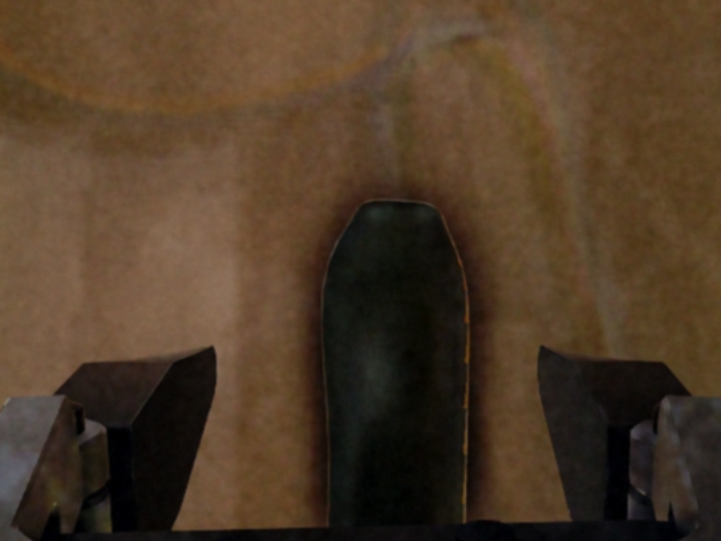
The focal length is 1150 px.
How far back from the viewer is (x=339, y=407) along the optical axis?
0.229 metres

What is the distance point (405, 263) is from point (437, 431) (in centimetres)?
3.4

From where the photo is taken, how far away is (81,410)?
120 millimetres

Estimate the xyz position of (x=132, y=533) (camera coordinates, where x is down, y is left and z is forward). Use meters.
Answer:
(0.022, 0.019, 0.095)

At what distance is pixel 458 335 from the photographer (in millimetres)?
231

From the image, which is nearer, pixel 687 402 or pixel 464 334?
pixel 687 402

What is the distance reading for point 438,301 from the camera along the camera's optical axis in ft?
0.760

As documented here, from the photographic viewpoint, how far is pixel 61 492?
10.2 cm

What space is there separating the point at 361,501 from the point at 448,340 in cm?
3.6

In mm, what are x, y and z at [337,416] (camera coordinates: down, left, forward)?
(29, 4, 228)

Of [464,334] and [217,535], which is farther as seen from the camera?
[464,334]

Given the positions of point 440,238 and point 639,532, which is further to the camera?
point 440,238

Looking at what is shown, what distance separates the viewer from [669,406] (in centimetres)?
10.5

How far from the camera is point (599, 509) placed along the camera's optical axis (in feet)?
0.427

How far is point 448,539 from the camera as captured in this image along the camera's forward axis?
92mm

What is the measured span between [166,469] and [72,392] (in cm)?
1.6
